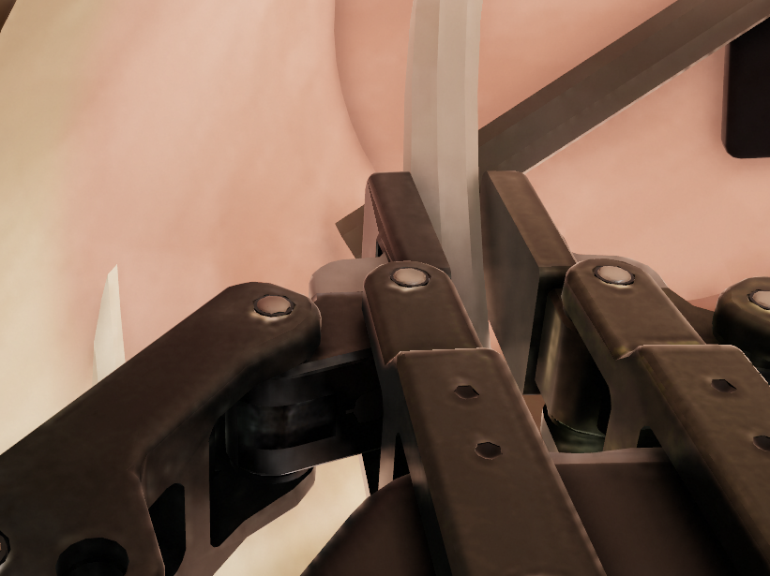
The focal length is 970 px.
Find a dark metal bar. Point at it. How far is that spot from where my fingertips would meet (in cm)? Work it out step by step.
Where the fingertips would meet: at (439, 222), depth ≈ 17.0 cm
Dark metal bar: at (657, 36), depth ≈ 22.9 cm
Ahead = object depth − fingertip depth = 22.9 − 17.0 = 5.9 cm
Right of the fingertips ≈ 6.0 cm
Down from the fingertips ≈ -4.3 cm
Straight-line distance = √(ahead² + right² + down²) = √(5.9² + 6.0² + (-4.3)²) = 9.4 cm
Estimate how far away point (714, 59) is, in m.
0.259
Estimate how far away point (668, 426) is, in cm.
9.5
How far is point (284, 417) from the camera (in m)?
0.117
